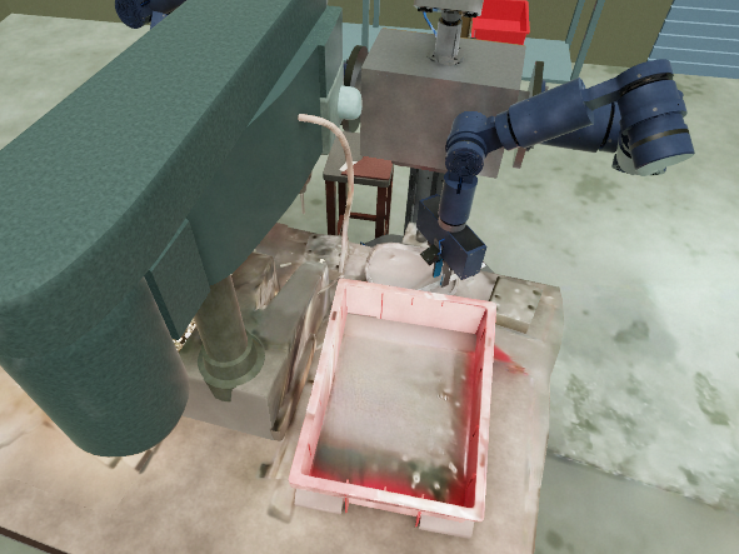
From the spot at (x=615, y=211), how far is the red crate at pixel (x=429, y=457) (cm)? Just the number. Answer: 212.0
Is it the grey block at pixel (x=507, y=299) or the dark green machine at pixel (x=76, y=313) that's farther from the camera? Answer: grey block
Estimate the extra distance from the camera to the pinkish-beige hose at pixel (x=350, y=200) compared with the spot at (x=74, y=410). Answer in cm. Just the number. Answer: 44.4
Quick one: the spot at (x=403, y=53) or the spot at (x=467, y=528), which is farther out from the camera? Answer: spot at (x=403, y=53)
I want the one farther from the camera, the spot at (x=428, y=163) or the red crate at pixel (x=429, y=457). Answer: spot at (x=428, y=163)
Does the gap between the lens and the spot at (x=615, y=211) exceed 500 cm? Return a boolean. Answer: false
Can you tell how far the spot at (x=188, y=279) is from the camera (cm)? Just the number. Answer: 60.8
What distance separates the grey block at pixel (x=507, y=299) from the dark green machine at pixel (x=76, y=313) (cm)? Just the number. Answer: 91.9
